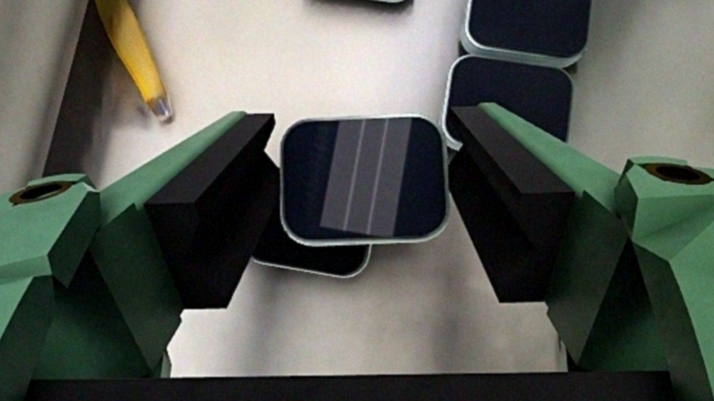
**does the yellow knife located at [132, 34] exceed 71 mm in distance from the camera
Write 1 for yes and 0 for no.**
1

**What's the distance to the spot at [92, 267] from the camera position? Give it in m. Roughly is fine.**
about 0.04 m

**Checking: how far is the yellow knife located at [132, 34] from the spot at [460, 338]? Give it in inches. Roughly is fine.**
about 7 in

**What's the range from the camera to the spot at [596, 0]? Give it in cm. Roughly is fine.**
about 14 cm

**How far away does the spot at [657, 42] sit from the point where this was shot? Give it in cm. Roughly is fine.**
about 14 cm

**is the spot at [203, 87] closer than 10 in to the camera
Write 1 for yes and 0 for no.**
1

